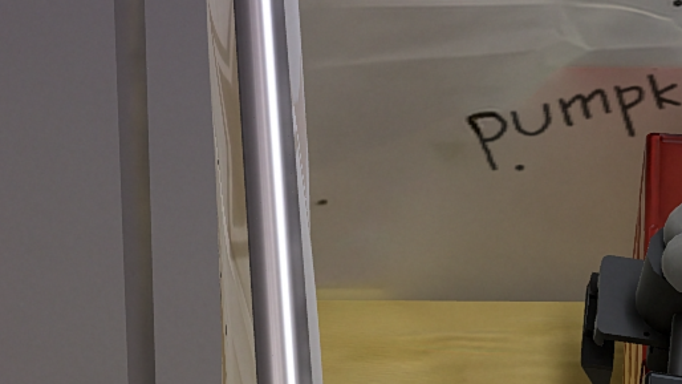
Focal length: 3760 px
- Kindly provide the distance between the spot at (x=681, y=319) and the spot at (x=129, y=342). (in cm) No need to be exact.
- approx 76 cm
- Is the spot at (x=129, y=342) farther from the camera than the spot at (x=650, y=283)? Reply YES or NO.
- YES
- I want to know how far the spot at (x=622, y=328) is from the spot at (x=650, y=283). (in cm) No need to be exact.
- Straight line: 4 cm.
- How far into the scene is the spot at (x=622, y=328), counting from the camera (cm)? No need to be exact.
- It's about 231 cm away.
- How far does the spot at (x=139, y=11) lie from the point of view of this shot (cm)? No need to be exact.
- Somewhere near 268 cm.
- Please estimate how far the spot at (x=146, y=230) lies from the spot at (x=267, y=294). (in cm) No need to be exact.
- Roughly 149 cm.
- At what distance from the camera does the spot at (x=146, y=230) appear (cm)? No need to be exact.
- 285 cm.
